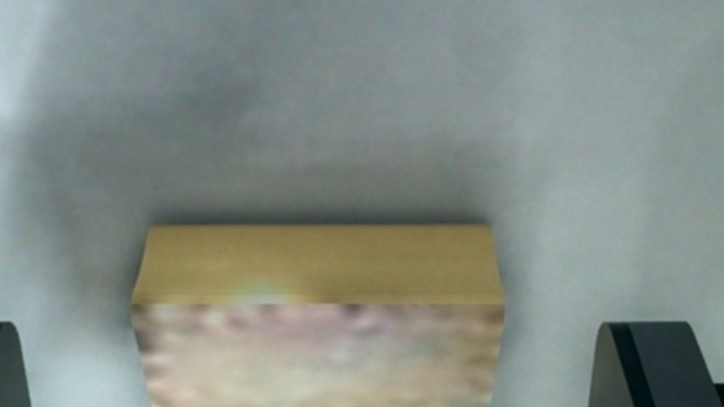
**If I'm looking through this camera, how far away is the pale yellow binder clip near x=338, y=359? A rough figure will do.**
5 inches.

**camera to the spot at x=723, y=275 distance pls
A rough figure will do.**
5 inches.

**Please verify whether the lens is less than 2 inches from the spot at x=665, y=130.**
No.

